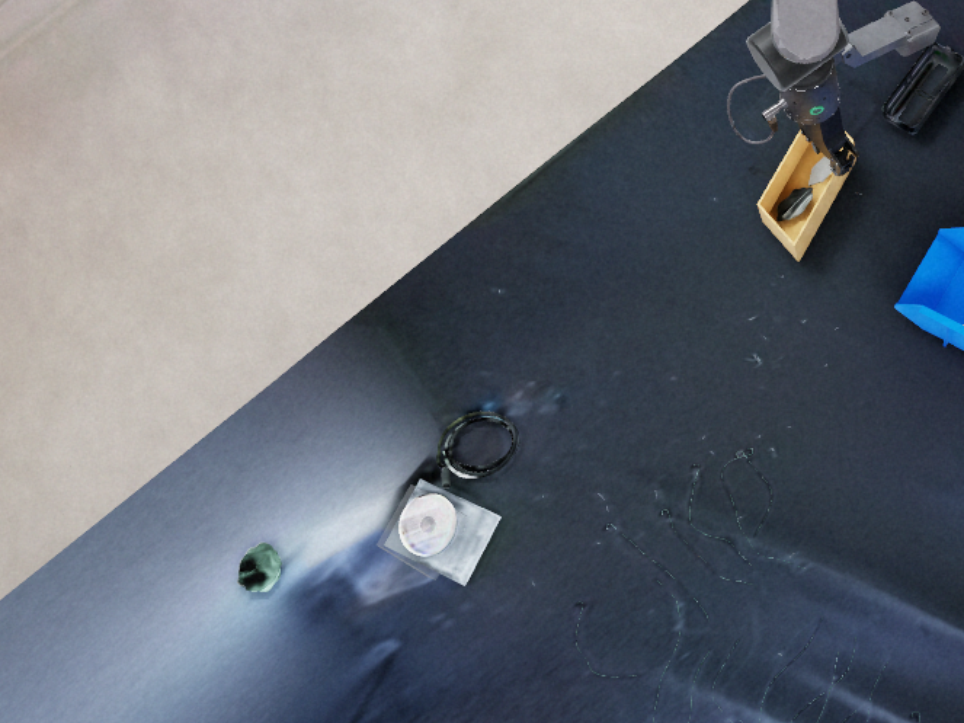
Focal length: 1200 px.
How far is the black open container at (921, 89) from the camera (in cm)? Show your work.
Physical size: about 11.6 cm
Edges: (895, 124), (952, 48)
Size in pixels = sqrt((952 - 895)^2 + (124 - 48)^2) = 95 px
Depth = focal length * physical size / size in pixels = 1200 * 11.6 / 95 = 146.5 cm
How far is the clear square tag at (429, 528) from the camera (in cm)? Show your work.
Physical size: about 11.0 cm
Edges: (395, 510), (481, 555)
Size in pixels = sqrt((481 - 395)^2 + (555 - 510)^2) = 97 px
Depth = focal length * physical size / size in pixels = 1200 * 11.0 / 97 = 136.1 cm
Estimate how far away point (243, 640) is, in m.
1.348
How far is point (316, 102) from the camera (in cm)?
252.1
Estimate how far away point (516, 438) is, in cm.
135.6
